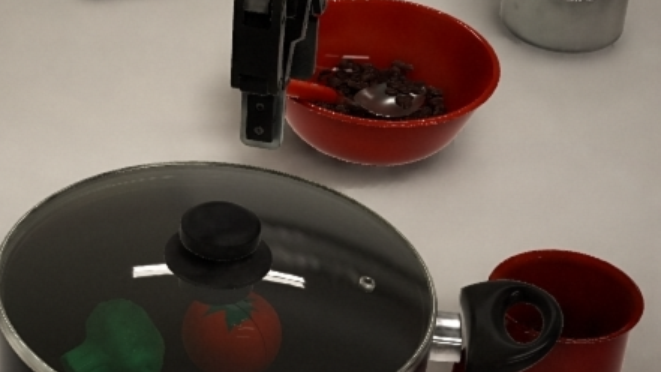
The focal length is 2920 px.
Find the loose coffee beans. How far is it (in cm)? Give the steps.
Location: (372, 75)
Opposite edges: (335, 73), (381, 83)
Size in the image = √((381 - 335)² + (83 - 73)²) = 47 px
True size ≈ 3.2 cm
Depth = focal length · true size / size in the image = 2920 · 3.2 / 47 = 198.8 cm
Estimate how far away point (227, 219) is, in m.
1.583
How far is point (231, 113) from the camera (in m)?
1.971
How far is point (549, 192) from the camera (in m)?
1.917
